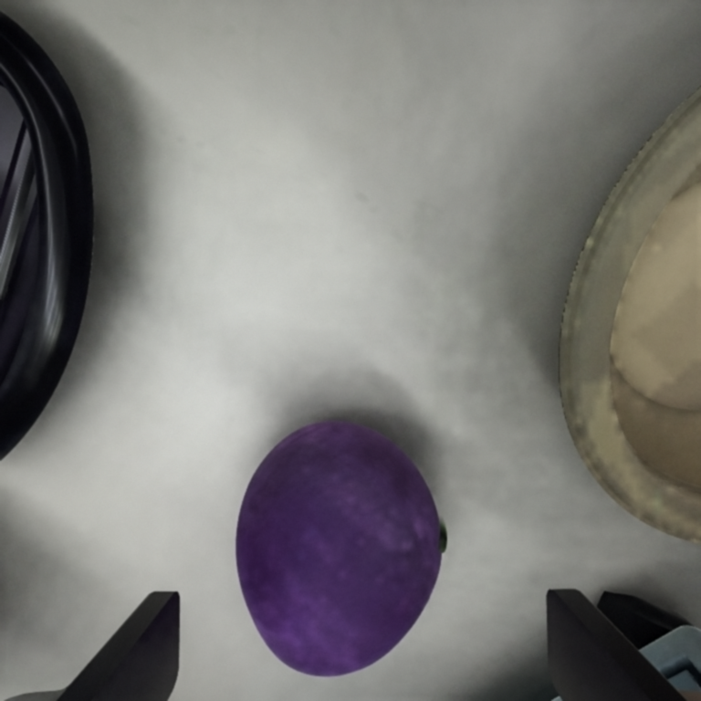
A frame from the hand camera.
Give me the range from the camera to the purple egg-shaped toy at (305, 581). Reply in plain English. Looking through the camera, the purple egg-shaped toy at (305, 581) is about 4.3 inches away.
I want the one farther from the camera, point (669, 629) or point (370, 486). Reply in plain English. Between point (669, 629) and point (370, 486), the object deeper in the scene is point (669, 629).
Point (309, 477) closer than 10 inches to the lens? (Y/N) Y
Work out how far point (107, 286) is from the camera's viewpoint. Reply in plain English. Measured from the camera, point (107, 286) is 5.7 inches away.
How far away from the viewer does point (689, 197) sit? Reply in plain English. The distance from the camera to point (689, 197) is 5.4 inches.
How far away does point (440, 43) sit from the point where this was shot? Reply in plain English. Seen from the camera, point (440, 43) lies at a depth of 4.9 inches.
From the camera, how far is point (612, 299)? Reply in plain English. The distance from the camera to point (612, 299) is 4.3 inches.
